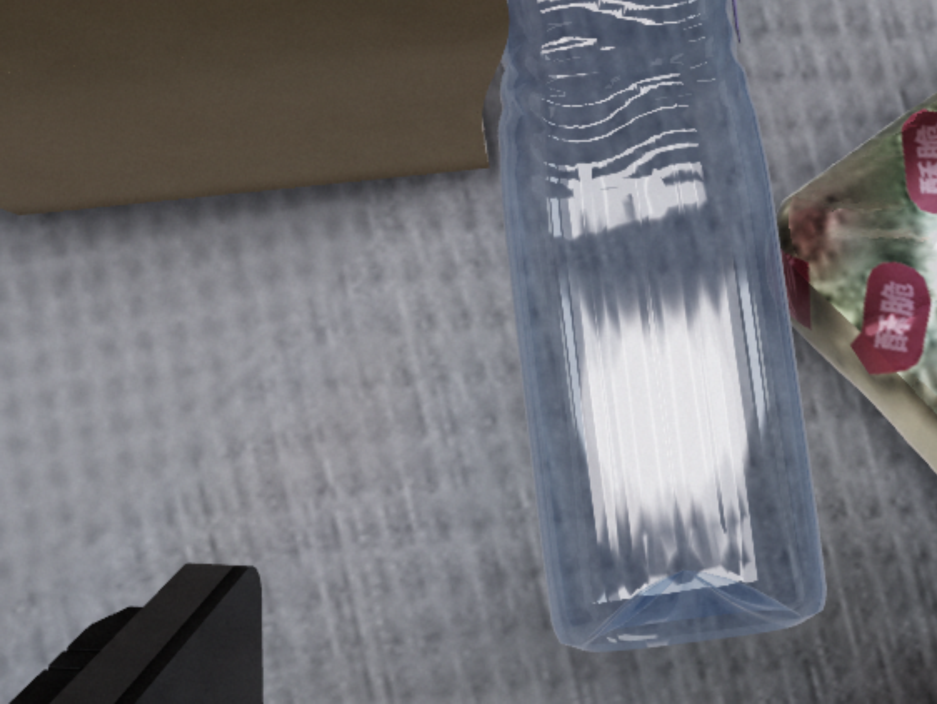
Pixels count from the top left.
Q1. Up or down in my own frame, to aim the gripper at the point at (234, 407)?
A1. Down

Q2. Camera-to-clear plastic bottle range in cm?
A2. Around 26.1 cm

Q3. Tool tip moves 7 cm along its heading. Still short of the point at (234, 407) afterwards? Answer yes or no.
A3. Yes

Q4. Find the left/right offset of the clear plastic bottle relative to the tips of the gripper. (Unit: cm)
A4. Left by 0.4 cm

